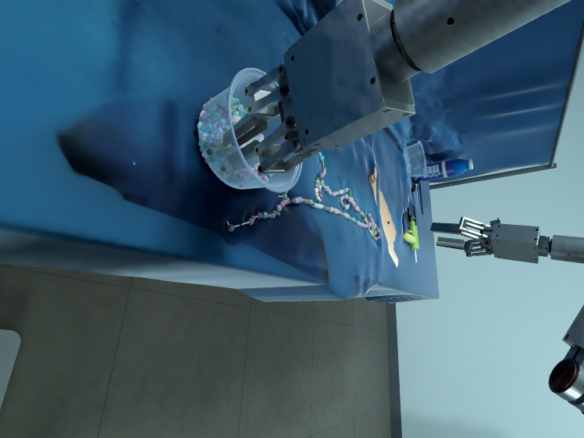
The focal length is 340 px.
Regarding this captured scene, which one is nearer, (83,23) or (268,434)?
(83,23)

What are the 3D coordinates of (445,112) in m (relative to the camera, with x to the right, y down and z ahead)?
(0.510, -0.355, 1.117)

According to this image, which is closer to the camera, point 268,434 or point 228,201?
point 228,201

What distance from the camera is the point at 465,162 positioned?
4.233 ft

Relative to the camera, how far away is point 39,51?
0.816ft

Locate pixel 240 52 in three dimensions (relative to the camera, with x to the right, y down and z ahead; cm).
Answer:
(-7.2, -23.4, 47.4)

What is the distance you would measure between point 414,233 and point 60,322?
3.548 ft

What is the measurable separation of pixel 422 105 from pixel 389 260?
1.668 feet

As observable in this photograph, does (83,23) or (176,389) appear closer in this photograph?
(83,23)

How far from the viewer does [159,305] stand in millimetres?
1142

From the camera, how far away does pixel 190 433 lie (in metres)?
1.174

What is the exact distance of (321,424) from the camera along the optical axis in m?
1.909

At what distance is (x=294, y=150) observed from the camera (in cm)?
28.5

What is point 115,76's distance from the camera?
0.293m

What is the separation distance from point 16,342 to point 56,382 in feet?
0.547

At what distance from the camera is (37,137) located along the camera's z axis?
241 mm

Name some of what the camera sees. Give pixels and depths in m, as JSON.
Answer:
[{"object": "tan strip", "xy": [392, 233], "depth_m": 0.982}, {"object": "clear bowl", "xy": [228, 150], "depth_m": 0.346}, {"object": "bead string", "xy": [318, 189], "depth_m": 0.611}]

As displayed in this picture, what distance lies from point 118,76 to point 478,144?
1358 mm
